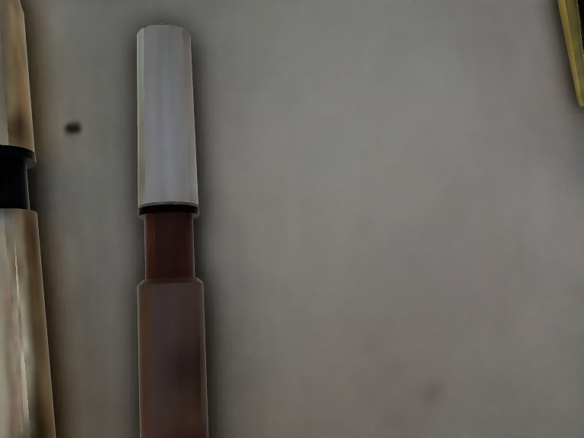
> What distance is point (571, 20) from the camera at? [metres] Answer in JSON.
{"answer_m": 0.146}
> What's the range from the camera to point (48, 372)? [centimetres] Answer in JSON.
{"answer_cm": 12.5}
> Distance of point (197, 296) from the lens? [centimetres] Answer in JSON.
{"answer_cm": 12.6}
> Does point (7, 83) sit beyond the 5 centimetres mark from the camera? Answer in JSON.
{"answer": true}
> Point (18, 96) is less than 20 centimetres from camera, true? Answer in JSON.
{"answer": true}
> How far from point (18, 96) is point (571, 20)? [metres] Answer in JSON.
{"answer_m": 0.133}
